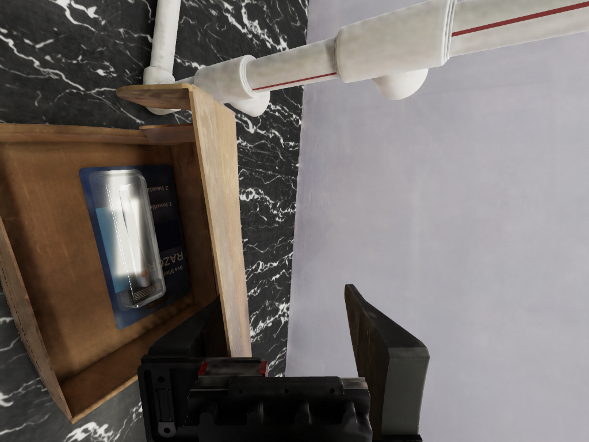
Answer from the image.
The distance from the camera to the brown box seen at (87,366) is 28 cm.
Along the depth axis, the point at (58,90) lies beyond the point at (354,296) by 7 cm.
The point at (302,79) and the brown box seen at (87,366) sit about 38 cm from each other.
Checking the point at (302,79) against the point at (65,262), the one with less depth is the point at (302,79).
